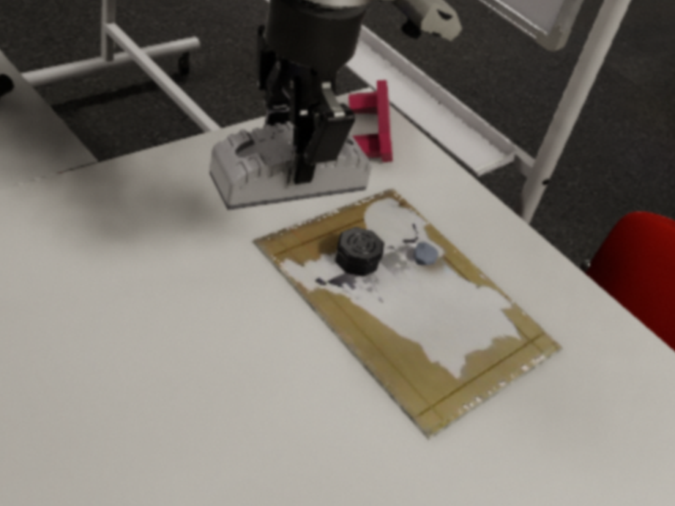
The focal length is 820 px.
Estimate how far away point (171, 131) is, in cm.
218.4
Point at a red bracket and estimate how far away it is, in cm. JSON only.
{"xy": [360, 106], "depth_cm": 113.6}
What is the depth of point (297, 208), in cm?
96.9
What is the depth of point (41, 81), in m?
2.041
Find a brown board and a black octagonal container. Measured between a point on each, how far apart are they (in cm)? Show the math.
Brown board: at (399, 319), depth ≈ 87.2 cm
Black octagonal container: at (363, 254), depth ≈ 89.4 cm
Difference in the image plane ≈ 7.8 cm
Depth difference = 89.4 - 87.2 = 2.2 cm
Distance = sqrt(difference in the image plane^2 + depth difference^2) = sqrt(7.8^2 + 2.2^2) = 8.1 cm
